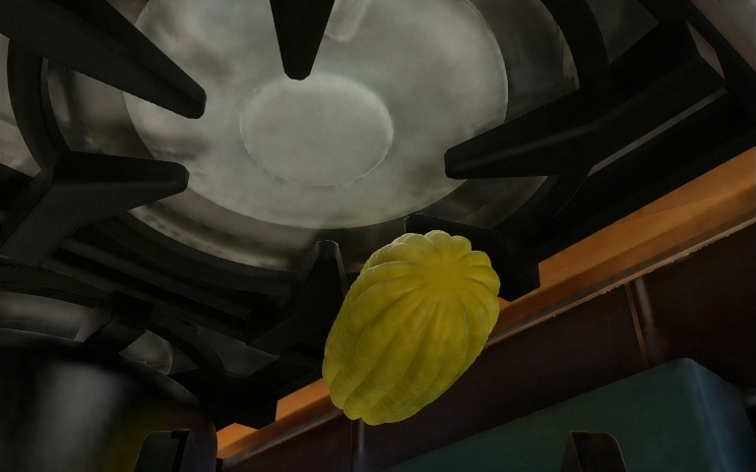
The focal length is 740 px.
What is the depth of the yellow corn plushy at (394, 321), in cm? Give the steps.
True span ≈ 2.9 cm
Edges: (345, 297), (474, 361)
Span in the image = √((474 − 345)² + (361 − 297)²) = 144 px
Distance from the camera = focal length × true span / span in the image = 740 × 2.9 / 144 = 14.9 cm
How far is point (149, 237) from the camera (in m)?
0.175
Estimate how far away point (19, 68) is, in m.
0.132
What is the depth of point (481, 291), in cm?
13.7
